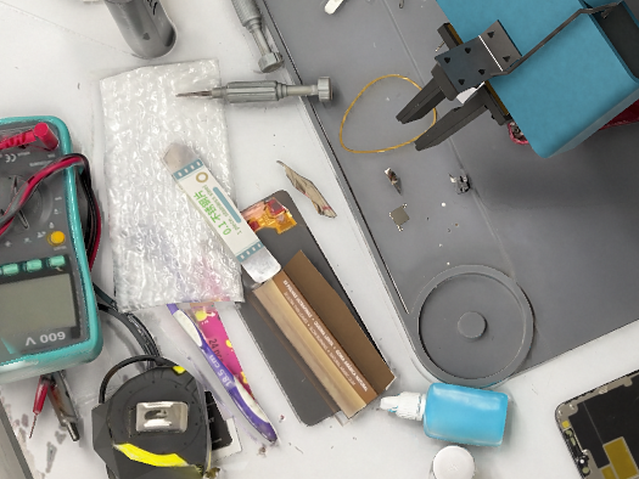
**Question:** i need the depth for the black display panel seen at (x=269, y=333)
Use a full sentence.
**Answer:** Measured from the camera, the black display panel seen at (x=269, y=333) is 103.1 centimetres away.

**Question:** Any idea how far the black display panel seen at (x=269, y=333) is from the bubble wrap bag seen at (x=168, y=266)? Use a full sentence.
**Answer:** The distance of the black display panel seen at (x=269, y=333) from the bubble wrap bag seen at (x=168, y=266) is about 8.4 centimetres.

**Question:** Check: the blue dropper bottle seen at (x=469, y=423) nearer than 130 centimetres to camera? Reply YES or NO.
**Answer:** YES

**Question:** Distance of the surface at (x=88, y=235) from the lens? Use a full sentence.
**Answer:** Along the camera's viewing axis, the surface at (x=88, y=235) is 104.0 centimetres out.

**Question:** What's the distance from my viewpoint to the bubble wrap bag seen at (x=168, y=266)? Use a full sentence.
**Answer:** The bubble wrap bag seen at (x=168, y=266) appears at a camera distance of 102.5 centimetres.

